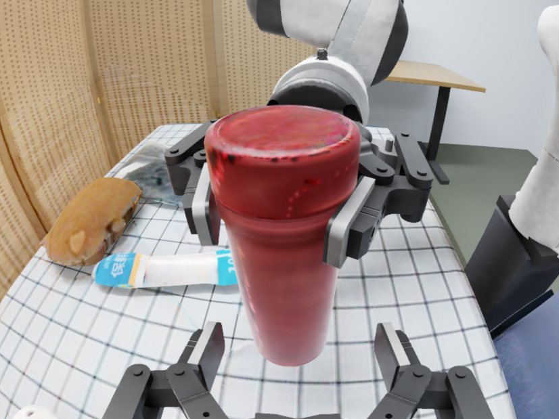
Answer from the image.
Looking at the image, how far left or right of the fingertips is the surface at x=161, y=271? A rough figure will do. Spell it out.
Left by seventeen centimetres

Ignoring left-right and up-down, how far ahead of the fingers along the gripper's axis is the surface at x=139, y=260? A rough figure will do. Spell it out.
Sixteen centimetres

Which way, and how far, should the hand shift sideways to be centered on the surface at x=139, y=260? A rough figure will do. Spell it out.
Left by twenty-one centimetres

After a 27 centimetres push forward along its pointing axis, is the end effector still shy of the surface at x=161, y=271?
No

